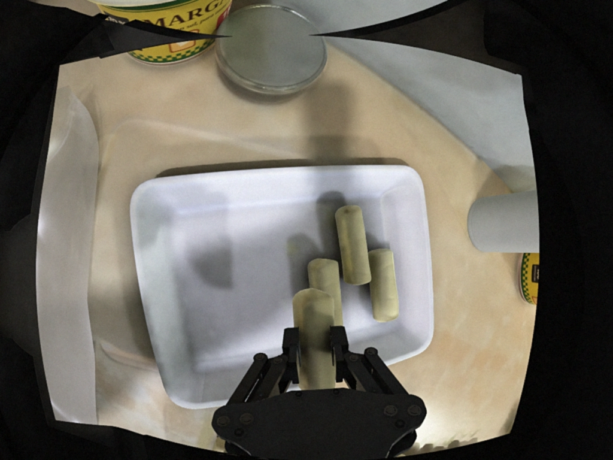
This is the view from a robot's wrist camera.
### In this image, is pixel [480, 362] over 700mm away from the camera? True or false?
False.

### Kindly provide the distance between pixel [466, 326] and the pale dough roll seen at [384, 269].
Around 165mm.

### How far is the pale dough roll seen at [384, 269] from where the picture was taken?
Its depth is about 247mm.

### Could you estimate how far pixel [94, 335] is from the camera?
Its depth is about 191mm.

### Estimate depth: pixel [471, 289].
Depth: 310mm.

### Let me know the depth of pixel [294, 450].
Depth: 88mm.

### Say whether pixel [172, 52] is located less than 80mm from the camera that shot this. True or false?
False.

